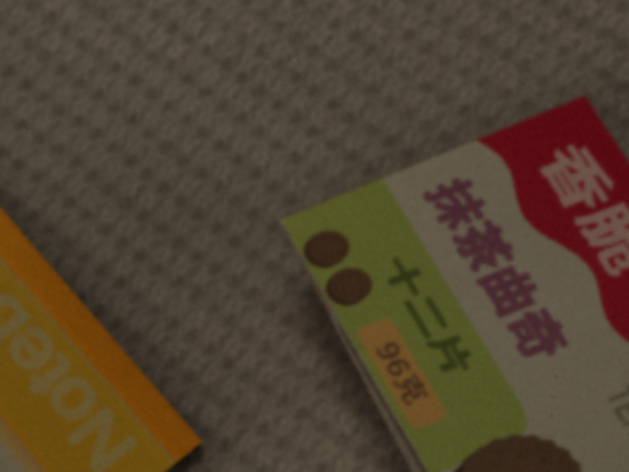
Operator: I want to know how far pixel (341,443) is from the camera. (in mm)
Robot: 918 mm.
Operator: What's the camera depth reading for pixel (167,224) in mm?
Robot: 951 mm.
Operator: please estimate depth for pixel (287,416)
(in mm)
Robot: 923 mm.
